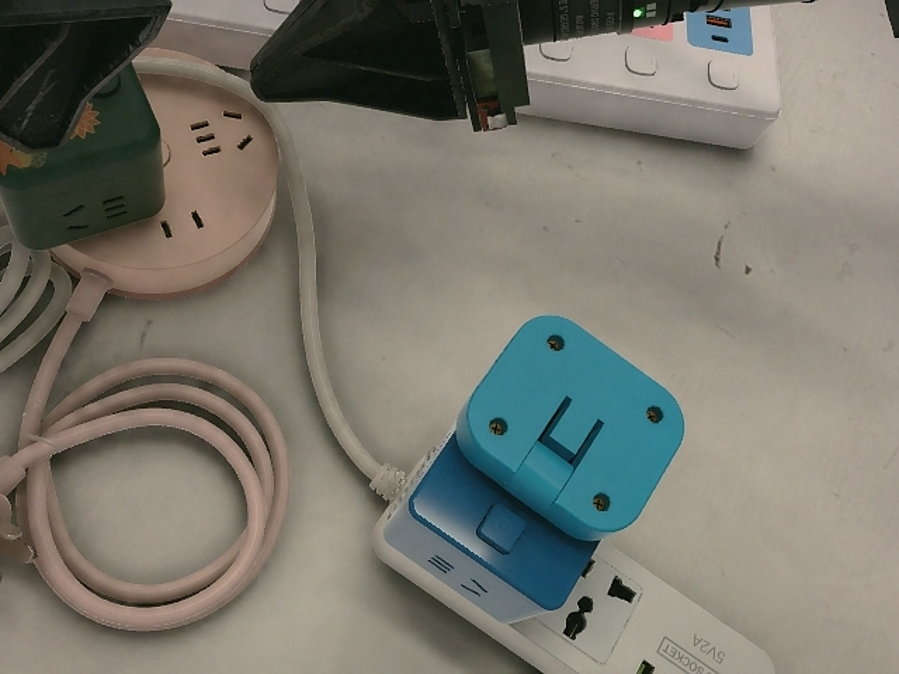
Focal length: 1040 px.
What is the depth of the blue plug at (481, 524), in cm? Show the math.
Actual span: about 6.1 cm
Endpoints: (416, 478), (572, 588)
Span in the image = sqrt((572 - 416)^2 + (588 - 478)^2) = 191 px
Depth = focal length * actual span / span in the image = 1040 * 6.1 / 191 = 33.2 cm
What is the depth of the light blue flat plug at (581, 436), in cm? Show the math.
Actual span: about 6.5 cm
Endpoints: (489, 369), (654, 489)
Span in the image = sqrt((654 - 489)^2 + (489 - 369)^2) = 204 px
Depth = focal length * actual span / span in the image = 1040 * 6.5 / 204 = 33.1 cm
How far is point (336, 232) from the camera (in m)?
0.457
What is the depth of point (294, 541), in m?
0.407
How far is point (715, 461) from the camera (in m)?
0.460
